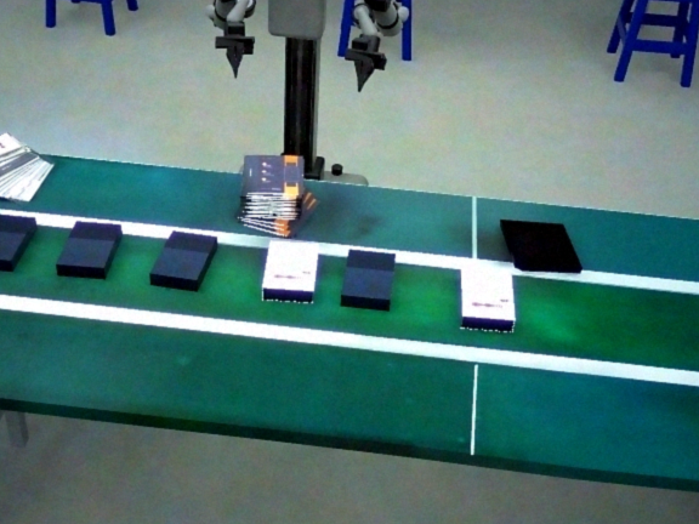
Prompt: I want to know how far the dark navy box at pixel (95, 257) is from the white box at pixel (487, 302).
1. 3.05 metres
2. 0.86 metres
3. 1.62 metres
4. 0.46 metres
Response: 2

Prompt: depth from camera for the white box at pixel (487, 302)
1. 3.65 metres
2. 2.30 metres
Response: 2

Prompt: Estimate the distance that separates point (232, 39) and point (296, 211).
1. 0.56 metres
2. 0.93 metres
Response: 1

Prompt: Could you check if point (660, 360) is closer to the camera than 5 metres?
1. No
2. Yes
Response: 2

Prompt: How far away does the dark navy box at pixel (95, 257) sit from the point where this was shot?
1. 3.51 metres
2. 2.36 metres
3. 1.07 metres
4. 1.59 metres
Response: 2

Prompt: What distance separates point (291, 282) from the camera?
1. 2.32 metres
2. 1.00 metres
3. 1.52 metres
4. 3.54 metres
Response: 1

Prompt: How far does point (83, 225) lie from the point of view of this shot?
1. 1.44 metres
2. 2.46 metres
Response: 2

